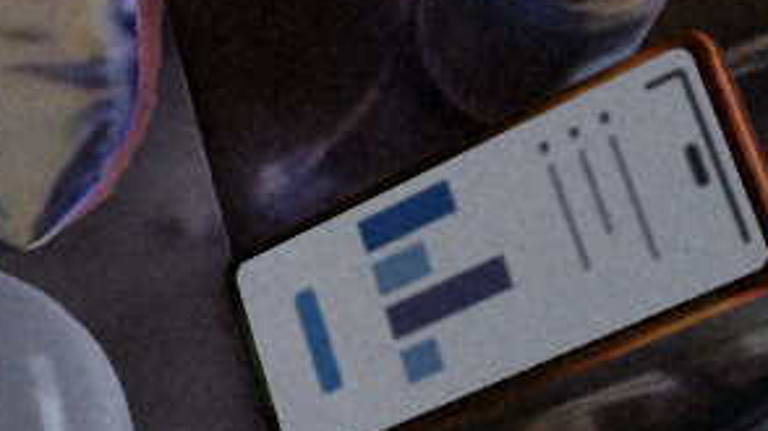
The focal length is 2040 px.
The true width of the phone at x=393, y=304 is 0.08 metres.
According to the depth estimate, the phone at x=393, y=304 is 0.61 metres from the camera.
